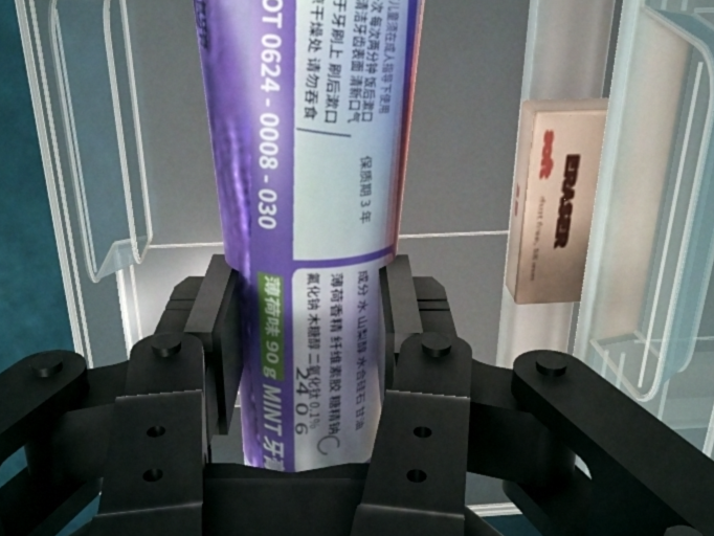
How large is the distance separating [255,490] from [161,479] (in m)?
0.013

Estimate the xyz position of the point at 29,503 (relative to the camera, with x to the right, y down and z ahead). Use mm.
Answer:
(-53, 38, 133)

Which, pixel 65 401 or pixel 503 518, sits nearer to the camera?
pixel 65 401

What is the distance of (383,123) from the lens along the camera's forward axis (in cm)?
16.2

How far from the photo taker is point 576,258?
23.8cm

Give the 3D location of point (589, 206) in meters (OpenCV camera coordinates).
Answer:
(0.064, -0.017, 0.231)

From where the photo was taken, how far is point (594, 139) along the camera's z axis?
22.2 centimetres

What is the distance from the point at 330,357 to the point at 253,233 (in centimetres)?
3.0

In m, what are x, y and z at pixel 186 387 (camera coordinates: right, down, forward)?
(-0.026, 0.019, 0.129)

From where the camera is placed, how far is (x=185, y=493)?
0.099m

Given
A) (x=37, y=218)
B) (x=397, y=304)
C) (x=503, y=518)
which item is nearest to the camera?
(x=397, y=304)

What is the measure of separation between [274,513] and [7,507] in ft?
0.176

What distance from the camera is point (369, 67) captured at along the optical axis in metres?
0.158

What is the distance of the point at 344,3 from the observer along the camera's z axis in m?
0.155

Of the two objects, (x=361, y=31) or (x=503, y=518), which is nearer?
(x=361, y=31)

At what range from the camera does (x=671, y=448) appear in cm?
11.6

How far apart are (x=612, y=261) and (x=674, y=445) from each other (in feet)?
0.242

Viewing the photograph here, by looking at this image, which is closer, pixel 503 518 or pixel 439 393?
pixel 439 393

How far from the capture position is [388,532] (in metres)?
0.090

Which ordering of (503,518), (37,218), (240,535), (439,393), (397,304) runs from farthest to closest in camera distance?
(503,518) → (37,218) → (397,304) → (439,393) → (240,535)

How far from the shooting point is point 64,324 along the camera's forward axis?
10.04 inches

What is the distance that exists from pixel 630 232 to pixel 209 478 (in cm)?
11.2

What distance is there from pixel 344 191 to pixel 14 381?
69 mm
